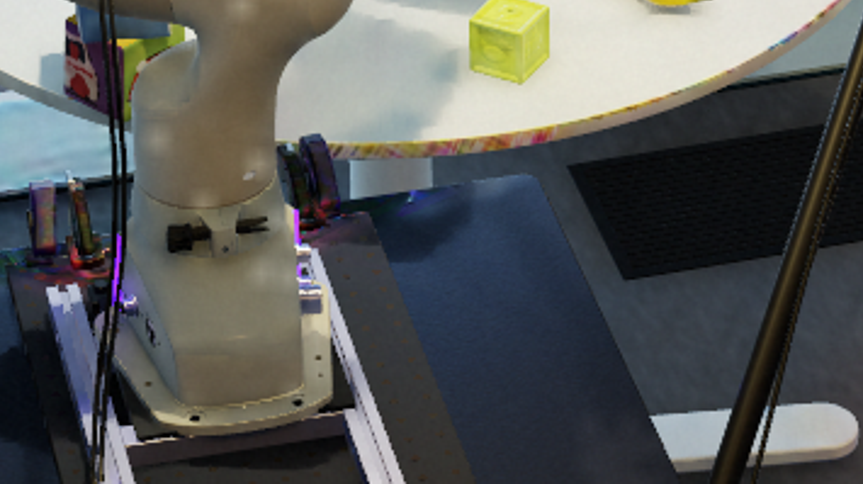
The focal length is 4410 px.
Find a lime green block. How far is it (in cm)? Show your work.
Pixel: (499, 42)
Edge pixels: (469, 38), (548, 38)
Apparent size = 548 − 469 = 79 px
Actual size ≈ 7.3 cm
Depth = focal length × actual size / apparent size = 4410 × 7.3 / 79 = 407.5 cm
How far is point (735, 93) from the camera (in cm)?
526.5
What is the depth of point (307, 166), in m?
3.694
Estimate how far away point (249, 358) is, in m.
3.367
